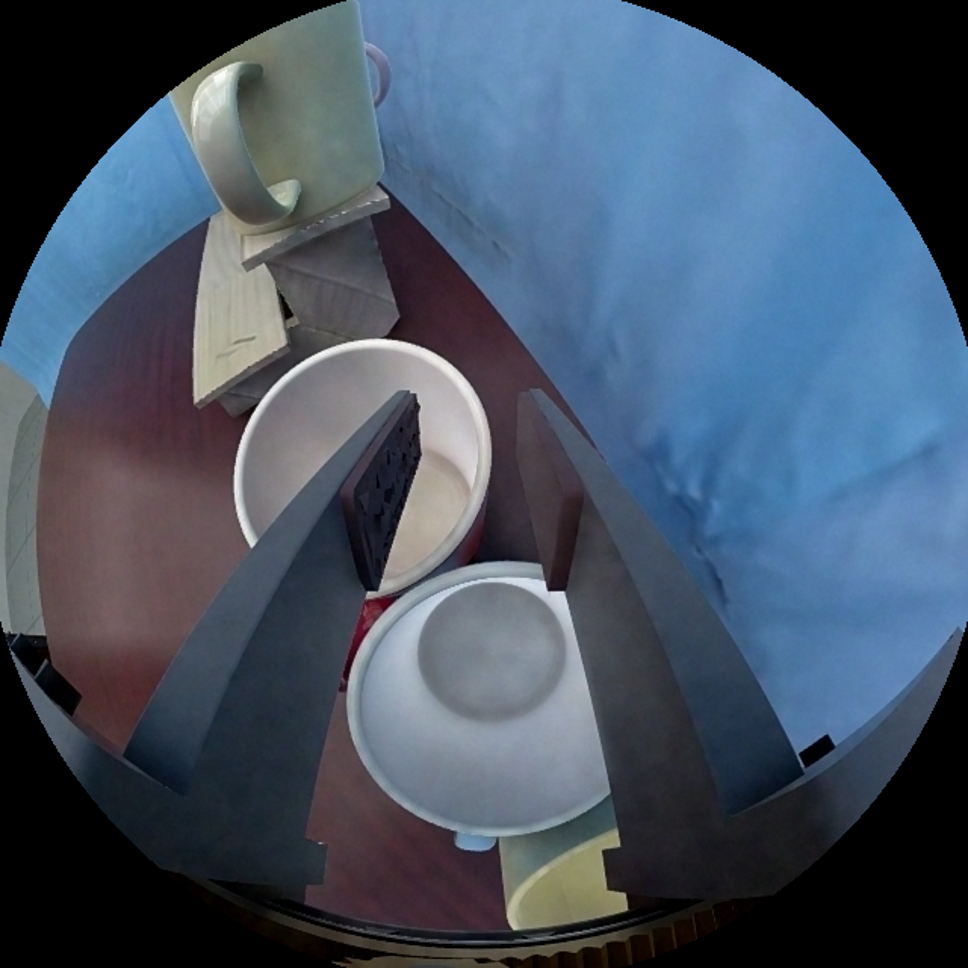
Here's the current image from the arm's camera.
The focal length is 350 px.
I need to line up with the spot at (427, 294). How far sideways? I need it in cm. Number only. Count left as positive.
+3.5
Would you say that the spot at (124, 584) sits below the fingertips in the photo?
Yes
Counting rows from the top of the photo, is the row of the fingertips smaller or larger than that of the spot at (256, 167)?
Larger
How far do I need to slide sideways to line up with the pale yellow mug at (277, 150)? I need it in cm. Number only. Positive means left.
+7.0
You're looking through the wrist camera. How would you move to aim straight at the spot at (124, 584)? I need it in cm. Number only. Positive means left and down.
+27.9, +11.4
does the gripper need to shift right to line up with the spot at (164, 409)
No
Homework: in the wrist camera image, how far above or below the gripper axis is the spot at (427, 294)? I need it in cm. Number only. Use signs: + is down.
-4.5
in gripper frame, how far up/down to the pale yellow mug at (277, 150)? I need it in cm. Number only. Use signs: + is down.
-10.5
